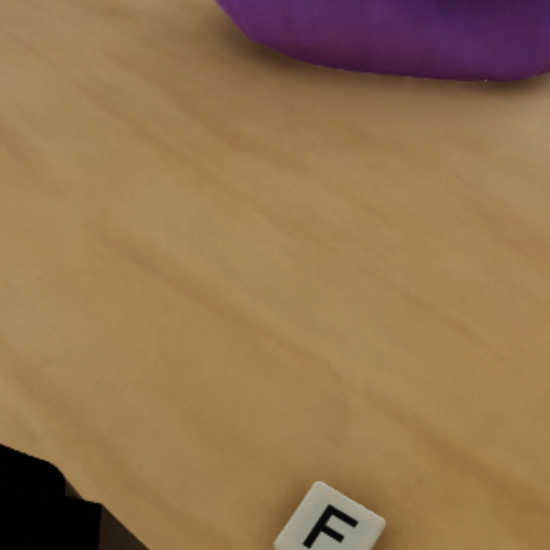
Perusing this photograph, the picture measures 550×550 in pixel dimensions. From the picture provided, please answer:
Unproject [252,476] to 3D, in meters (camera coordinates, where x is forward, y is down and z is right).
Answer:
(0.132, 0.047, -0.006)

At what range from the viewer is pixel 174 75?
0.744ft

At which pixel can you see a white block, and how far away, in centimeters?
[341, 534], 11.9 centimeters

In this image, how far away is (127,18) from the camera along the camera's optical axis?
10.15 inches

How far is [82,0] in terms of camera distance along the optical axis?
0.896ft

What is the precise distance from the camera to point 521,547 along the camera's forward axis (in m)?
0.119

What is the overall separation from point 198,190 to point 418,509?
116 millimetres

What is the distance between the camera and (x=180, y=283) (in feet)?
0.541

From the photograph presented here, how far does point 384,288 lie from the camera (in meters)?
0.164

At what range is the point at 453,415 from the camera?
0.460 ft

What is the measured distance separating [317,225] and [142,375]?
0.069 metres

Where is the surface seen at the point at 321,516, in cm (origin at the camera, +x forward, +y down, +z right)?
(12.2, 5.3, 1.0)

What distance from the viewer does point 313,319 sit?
15.8 cm

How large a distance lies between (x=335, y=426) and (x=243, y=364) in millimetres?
28

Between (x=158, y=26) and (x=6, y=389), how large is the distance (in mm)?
180
